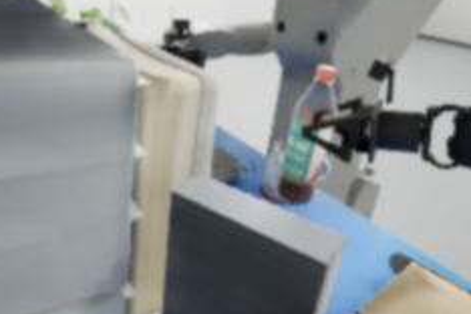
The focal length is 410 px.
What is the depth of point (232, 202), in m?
0.306
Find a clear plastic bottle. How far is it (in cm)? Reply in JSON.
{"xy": [300, 155], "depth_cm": 63.8}
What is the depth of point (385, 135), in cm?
56.8
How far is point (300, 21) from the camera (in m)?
0.885
